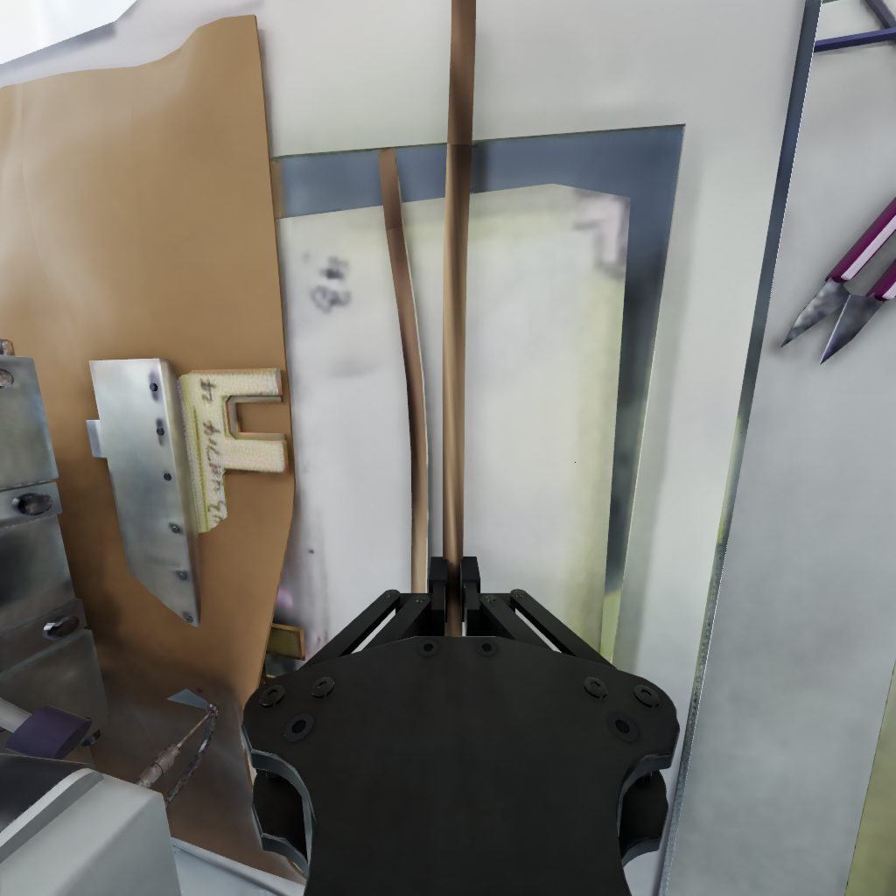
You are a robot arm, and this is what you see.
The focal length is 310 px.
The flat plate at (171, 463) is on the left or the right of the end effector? left
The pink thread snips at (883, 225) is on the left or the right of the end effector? right
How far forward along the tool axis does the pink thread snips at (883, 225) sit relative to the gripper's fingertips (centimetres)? 0.9
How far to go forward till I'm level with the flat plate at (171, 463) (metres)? 0.050
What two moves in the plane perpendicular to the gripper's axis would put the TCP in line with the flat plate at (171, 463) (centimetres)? left 16.3, up 3.8
